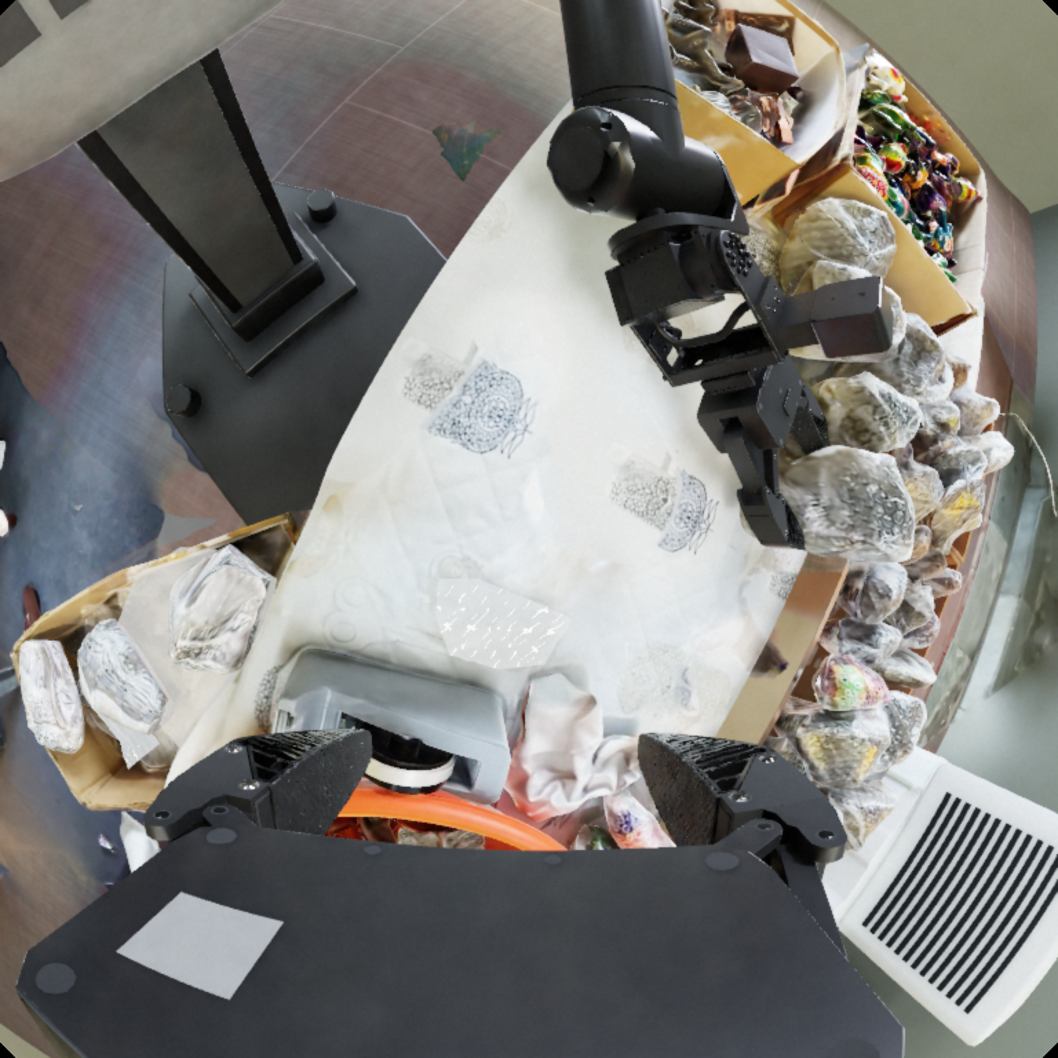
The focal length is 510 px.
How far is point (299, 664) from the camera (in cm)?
38.5
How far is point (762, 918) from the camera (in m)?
0.04
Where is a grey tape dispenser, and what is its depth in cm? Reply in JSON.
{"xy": [477, 730], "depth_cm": 37.0}
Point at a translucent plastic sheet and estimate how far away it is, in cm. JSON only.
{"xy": [488, 620], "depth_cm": 44.1}
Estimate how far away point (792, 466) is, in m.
0.43
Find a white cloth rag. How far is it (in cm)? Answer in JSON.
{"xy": [571, 763], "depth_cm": 42.5}
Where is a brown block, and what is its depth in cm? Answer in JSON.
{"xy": [774, 62], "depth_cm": 37.5}
